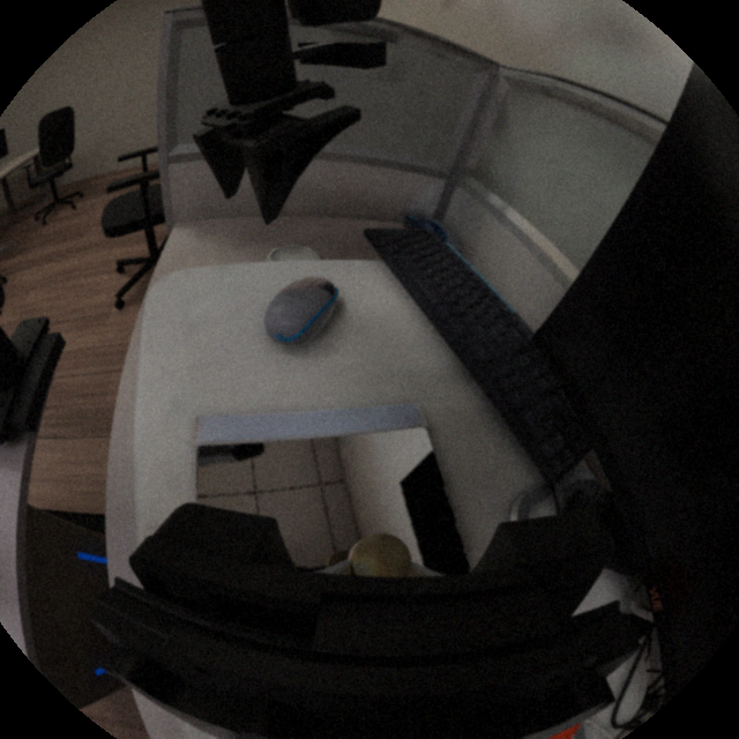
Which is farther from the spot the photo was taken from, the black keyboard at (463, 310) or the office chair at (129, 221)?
office chair
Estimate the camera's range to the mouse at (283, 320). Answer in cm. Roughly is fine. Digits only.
28
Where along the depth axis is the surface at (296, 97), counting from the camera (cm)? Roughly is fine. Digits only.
16
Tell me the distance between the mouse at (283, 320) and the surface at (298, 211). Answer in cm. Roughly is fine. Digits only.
42
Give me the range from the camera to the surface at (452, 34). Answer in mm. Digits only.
515
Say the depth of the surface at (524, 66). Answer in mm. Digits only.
368
